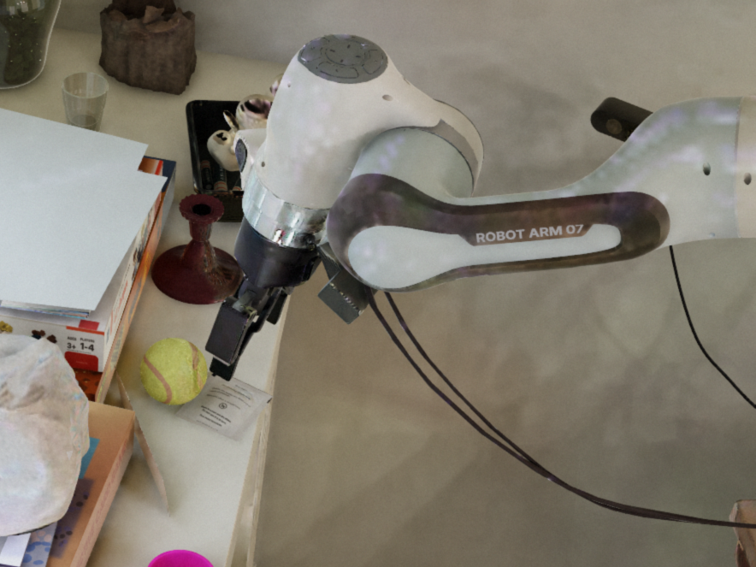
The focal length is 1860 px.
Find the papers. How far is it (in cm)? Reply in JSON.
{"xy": [59, 197], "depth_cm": 179.1}
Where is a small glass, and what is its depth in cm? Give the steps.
Position in the image: (82, 113)
Edge pixels: (62, 94), (105, 104)
Size in pixels = sqrt((105 - 62)^2 + (104 - 94)^2) = 44 px
True size: about 4.8 cm
Distance = focal length * true size / size in pixels = 1860 * 4.8 / 44 = 202.9 cm
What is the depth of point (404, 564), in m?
2.770
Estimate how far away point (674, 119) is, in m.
1.422
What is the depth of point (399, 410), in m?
2.571
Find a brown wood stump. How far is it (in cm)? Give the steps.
Position in the image: (151, 56)
Edge pixels: (100, 46), (194, 47)
Size in pixels = sqrt((194 - 100)^2 + (47 - 46)^2) = 94 px
True size: about 10.8 cm
Distance = focal length * true size / size in pixels = 1860 * 10.8 / 94 = 213.7 cm
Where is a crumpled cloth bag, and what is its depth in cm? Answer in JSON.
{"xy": [2, 408], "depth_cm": 146.3}
